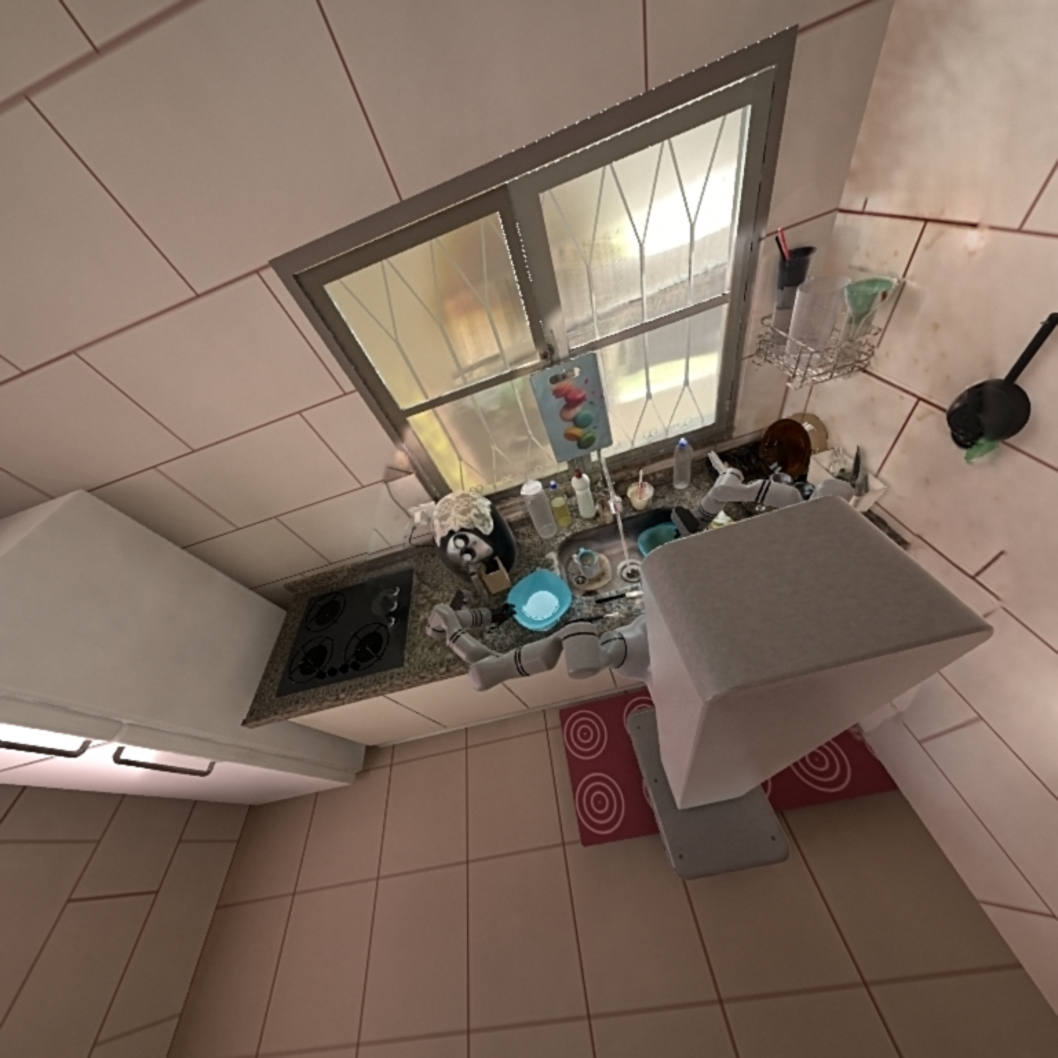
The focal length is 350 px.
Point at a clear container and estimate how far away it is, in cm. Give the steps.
Location: (820, 324)
Opposite edges: (795, 300), (838, 315)
Span in the image = sqrt((838 - 795)**2 + (315 - 300)**2) = 46 px
True span ~ 11.5 cm
Distance = focal length * true span / span in the image = 350 * 11.5 / 46 = 87.5 cm
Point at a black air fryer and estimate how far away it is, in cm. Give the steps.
Location: (471, 559)
Opposite edges: (452, 572), (514, 538)
Span in the image = sqrt((514 - 452)**2 + (572 - 538)**2) = 71 px
True span ~ 27.3 cm
Distance = focal length * true span / span in the image = 350 * 27.3 / 71 = 134.6 cm
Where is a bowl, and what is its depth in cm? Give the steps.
Location: (546, 587)
Opposite edges: (514, 616), (564, 582)
Span in the image = sqrt((564 - 514)**2 + (616 - 582)**2) = 60 px
True span ~ 21.7 cm
Distance = focal length * true span / span in the image = 350 * 21.7 / 60 = 126.6 cm
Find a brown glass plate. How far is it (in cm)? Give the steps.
Location: (794, 452)
Opposite edges: (768, 466), (805, 429)
Span in the image = sqrt((805 - 768)**2 + (466 - 429)**2) = 52 px
True span ~ 18.6 cm
Distance = focal length * true span / span in the image = 350 * 18.6 / 52 = 125.2 cm
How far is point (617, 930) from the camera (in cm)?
132.7
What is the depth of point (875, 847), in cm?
127.7
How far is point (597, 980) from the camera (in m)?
1.27
